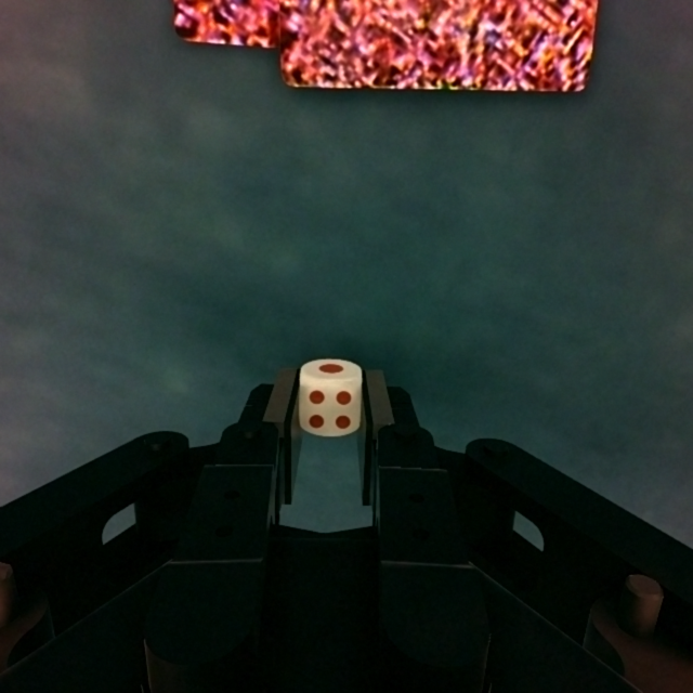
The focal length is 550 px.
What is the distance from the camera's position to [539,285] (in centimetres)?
17.9

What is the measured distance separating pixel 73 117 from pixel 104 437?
10.5 cm

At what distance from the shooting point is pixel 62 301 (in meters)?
0.18

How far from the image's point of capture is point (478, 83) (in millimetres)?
156

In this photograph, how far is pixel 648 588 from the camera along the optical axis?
0.255 feet

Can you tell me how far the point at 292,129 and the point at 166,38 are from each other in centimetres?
4.2

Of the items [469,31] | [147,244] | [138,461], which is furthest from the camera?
[147,244]

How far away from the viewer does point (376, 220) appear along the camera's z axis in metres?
0.17

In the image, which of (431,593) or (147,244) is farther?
(147,244)

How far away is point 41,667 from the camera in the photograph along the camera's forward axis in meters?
0.06

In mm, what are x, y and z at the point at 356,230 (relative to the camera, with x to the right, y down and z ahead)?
(3, -37, 173)

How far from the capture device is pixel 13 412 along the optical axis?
0.626ft

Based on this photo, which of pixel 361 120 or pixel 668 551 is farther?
pixel 361 120

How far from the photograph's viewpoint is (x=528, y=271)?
0.18 meters

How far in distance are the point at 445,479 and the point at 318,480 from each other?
4.49 inches

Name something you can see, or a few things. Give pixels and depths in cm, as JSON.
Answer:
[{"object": "white die", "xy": [327, 396], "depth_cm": 14.5}]

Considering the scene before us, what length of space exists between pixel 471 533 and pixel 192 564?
0.211 ft

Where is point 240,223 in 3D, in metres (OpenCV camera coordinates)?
(-0.033, -0.038, 0.171)
